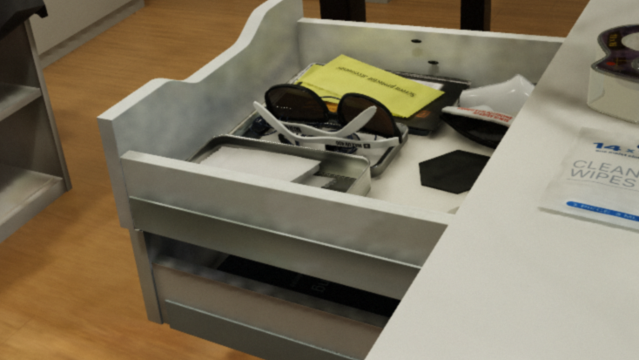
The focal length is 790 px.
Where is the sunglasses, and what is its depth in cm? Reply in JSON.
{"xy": [303, 103], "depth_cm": 72.9}
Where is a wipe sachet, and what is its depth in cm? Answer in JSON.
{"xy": [588, 186], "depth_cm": 36.0}
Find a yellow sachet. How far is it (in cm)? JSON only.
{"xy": [333, 74], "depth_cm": 80.1}
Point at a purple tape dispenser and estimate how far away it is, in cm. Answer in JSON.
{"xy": [631, 66], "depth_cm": 41.0}
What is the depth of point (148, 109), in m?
0.652
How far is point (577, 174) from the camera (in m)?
0.371
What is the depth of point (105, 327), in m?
1.455
